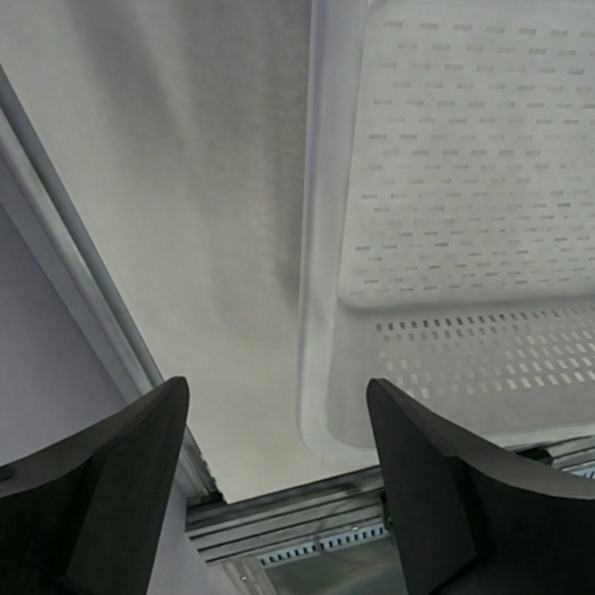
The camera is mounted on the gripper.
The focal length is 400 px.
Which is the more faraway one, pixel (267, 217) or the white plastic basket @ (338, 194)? pixel (267, 217)
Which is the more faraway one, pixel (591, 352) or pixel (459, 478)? pixel (591, 352)
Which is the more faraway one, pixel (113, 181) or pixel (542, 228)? pixel (542, 228)
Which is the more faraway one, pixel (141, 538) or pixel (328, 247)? pixel (328, 247)
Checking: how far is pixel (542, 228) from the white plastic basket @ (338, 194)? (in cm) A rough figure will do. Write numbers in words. twenty-two centimetres
